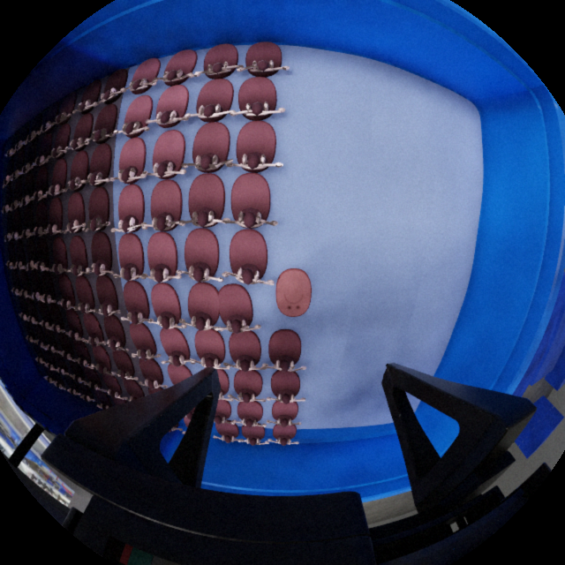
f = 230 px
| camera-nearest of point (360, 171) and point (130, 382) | point (360, 171) |
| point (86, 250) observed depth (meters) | 0.141 |
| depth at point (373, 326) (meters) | 0.165 |
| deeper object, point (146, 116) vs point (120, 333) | point (120, 333) |
